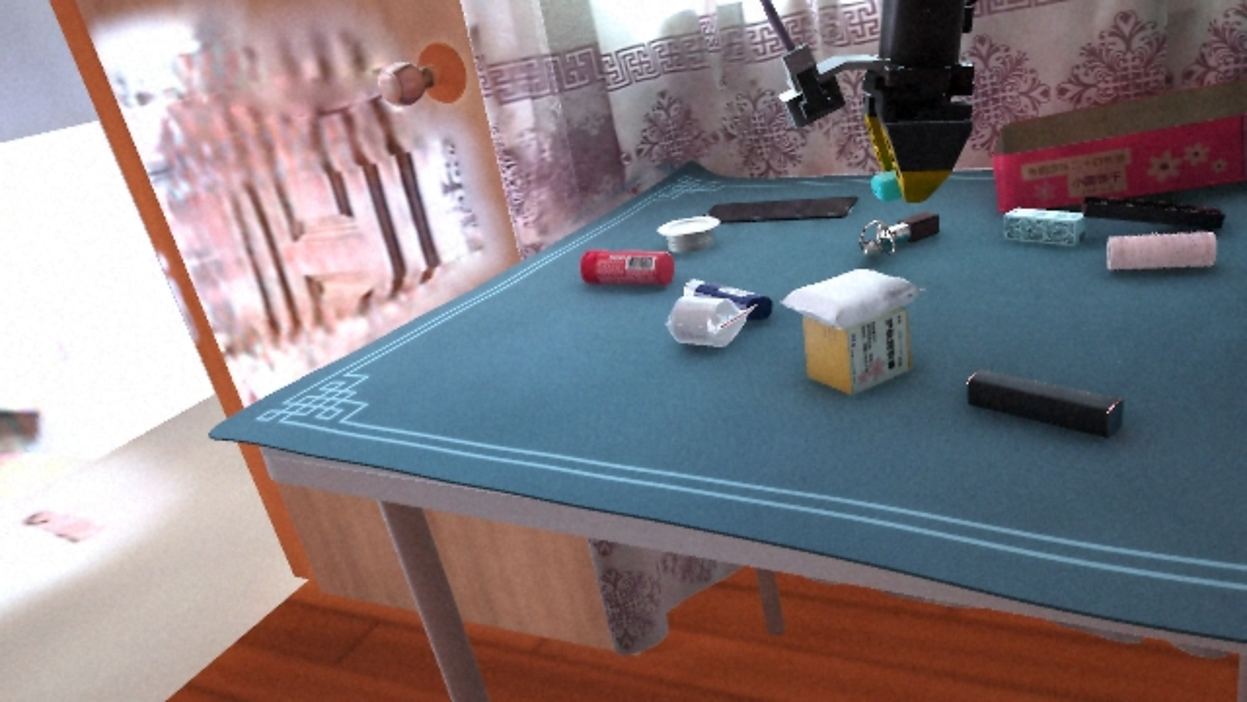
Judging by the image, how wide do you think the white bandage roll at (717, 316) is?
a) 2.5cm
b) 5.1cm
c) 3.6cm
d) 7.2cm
c
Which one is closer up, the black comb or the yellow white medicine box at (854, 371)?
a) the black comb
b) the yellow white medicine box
b
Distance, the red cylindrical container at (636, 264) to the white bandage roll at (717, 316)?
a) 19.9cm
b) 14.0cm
a
